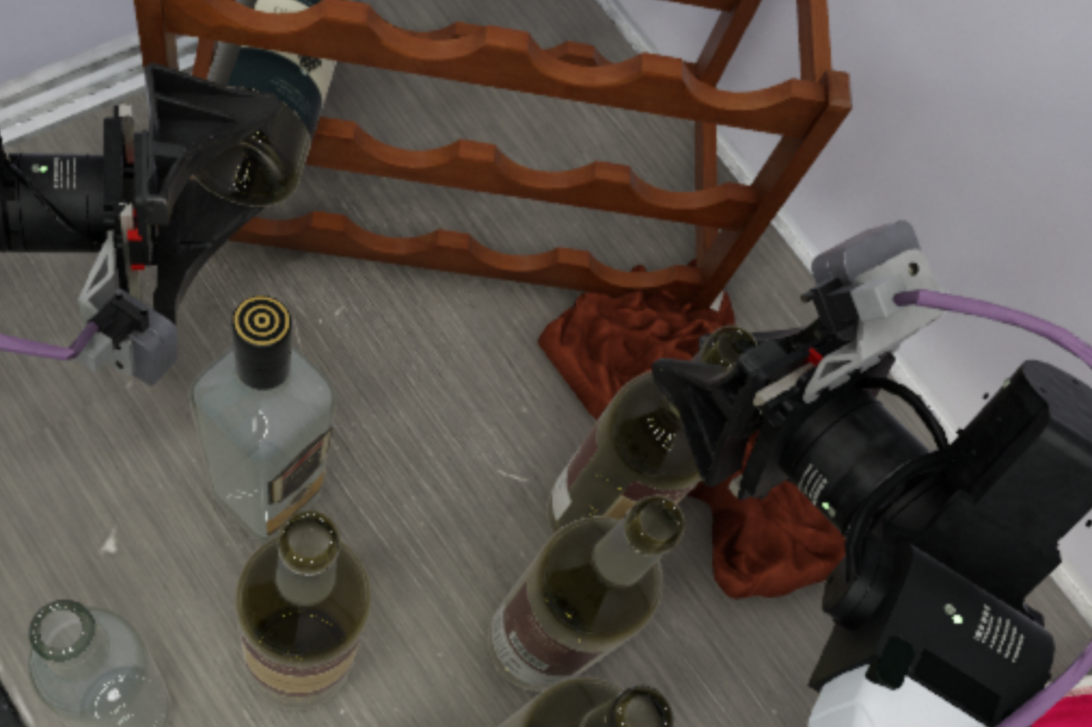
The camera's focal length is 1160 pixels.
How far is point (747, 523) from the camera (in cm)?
85.0
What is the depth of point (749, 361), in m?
0.537
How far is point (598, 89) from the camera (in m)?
0.716
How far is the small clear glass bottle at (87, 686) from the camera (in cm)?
57.5
